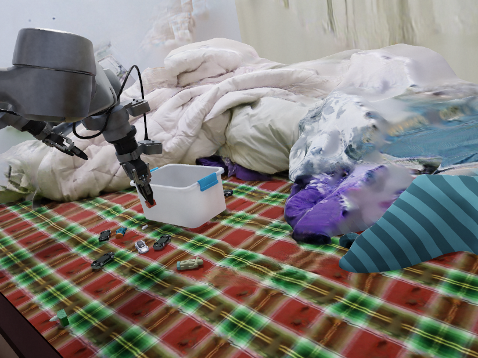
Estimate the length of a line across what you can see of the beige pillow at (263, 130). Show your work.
Actual size ~ 26.7 cm
Edges: (250, 169), (276, 97)
Size in the image = sqrt((276 - 250)**2 + (169 - 97)**2) = 77 px
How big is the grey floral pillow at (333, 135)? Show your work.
Actual size ~ 28.0 cm
Edges: (289, 166), (366, 112)
Size in the image = sqrt((366 - 289)**2 + (166 - 112)**2) = 94 px
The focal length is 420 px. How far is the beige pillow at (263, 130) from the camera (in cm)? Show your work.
Distance = focal length * actual size / size in the image = 420 * 26.7 / 77 = 145.6 cm
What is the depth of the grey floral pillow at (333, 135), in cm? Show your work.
Distance = focal length * actual size / size in the image = 420 * 28.0 / 94 = 125.1 cm
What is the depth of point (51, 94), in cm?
49.9
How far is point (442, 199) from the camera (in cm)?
88.3
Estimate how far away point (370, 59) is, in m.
1.50
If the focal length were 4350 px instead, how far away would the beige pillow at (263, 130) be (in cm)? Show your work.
Distance = focal length * actual size / size in the image = 4350 * 26.7 / 77 = 1508.4 cm
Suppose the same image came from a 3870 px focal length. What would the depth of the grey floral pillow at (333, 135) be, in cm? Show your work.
Distance = focal length * actual size / size in the image = 3870 * 28.0 / 94 = 1152.8 cm
